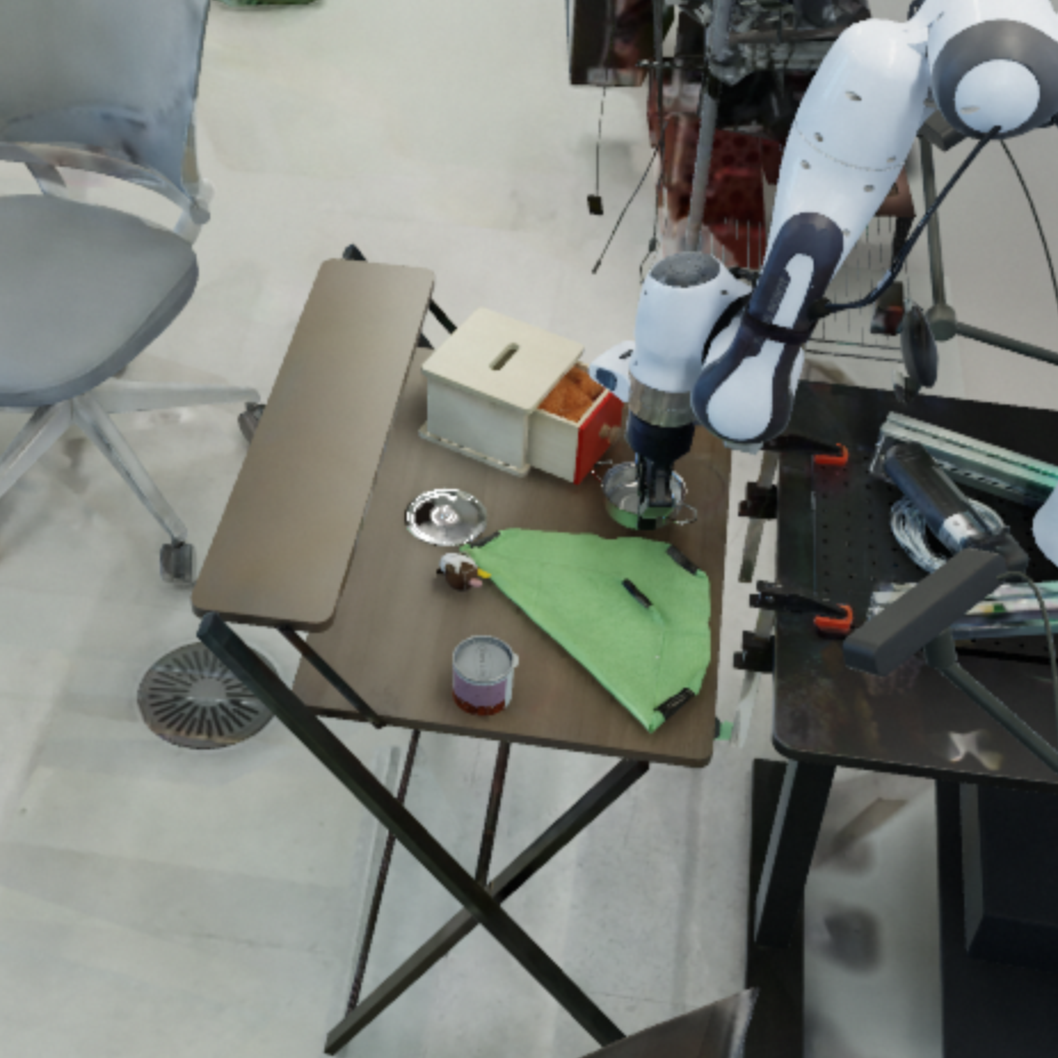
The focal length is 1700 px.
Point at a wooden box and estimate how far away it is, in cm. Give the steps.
Pixel: (469, 389)
Endpoints: (495, 465), (546, 331)
Apparent size = √((546 - 495)² + (465 - 331)²) = 143 px
True size ≈ 17.8 cm
Distance = focal length · true size / apparent size = 1700 · 17.8 / 143 = 211.6 cm
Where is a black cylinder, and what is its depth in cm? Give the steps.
Pixel: (931, 485)
Endpoints: (912, 559), (969, 498)
Apparent size = √((969 - 912)² + (559 - 498)²) = 83 px
True size ≈ 9.1 cm
Distance = focal length · true size / apparent size = 1700 · 9.1 / 83 = 186.4 cm
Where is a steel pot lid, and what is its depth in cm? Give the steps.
Pixel: (439, 510)
Endpoints: (405, 517), (486, 517)
Apparent size = 486 - 405 = 81 px
True size ≈ 9.6 cm
Distance = focal length · true size / apparent size = 1700 · 9.6 / 81 = 201.5 cm
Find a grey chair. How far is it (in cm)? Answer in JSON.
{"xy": [1, 325], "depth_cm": 263.9}
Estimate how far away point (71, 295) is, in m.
2.689
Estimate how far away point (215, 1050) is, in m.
2.260
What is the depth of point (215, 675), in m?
2.752
